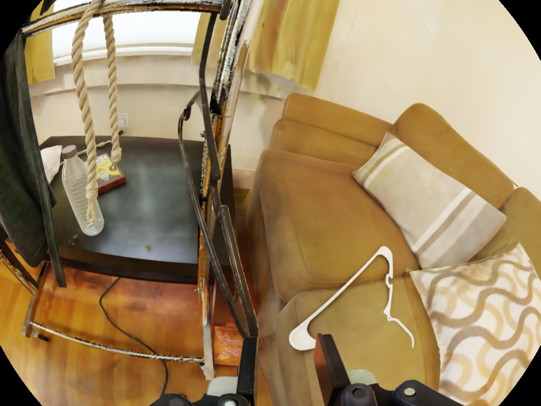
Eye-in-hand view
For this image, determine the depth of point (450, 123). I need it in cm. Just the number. 90.6
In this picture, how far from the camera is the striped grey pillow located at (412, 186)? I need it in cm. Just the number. 64.6
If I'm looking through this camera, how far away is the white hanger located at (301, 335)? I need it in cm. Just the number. 32.1
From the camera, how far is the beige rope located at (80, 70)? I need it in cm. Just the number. 10.3
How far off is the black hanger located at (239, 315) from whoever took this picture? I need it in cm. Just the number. 14.5
